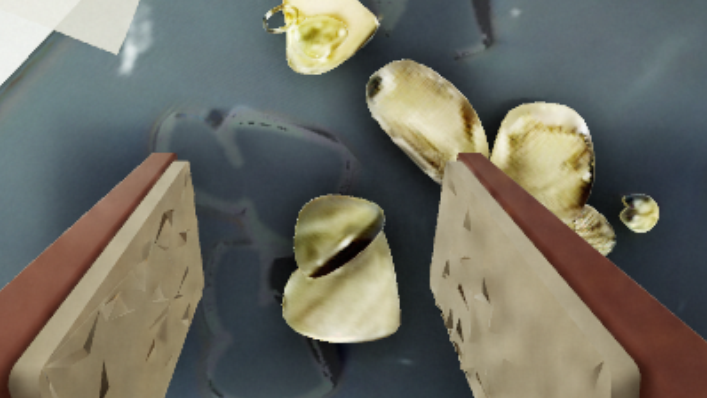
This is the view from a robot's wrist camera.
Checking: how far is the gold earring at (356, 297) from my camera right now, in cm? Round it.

It's 9 cm away.

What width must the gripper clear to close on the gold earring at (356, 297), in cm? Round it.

Around 2 cm, I'd say.

